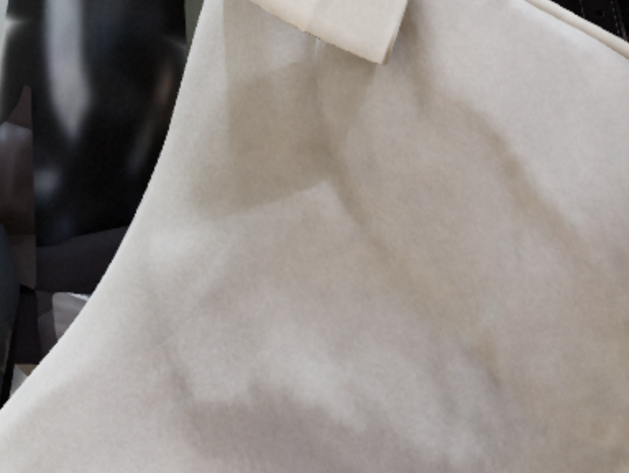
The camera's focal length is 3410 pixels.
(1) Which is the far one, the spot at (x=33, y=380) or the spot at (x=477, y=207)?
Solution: the spot at (x=33, y=380)
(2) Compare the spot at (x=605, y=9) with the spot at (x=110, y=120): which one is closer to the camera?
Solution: the spot at (x=605, y=9)
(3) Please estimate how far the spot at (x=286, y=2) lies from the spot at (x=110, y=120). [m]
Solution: 1.95 m
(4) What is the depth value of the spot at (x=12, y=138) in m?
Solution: 3.01 m
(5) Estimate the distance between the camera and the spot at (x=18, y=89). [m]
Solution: 3.06 m
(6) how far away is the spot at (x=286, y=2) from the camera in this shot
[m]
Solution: 1.13 m
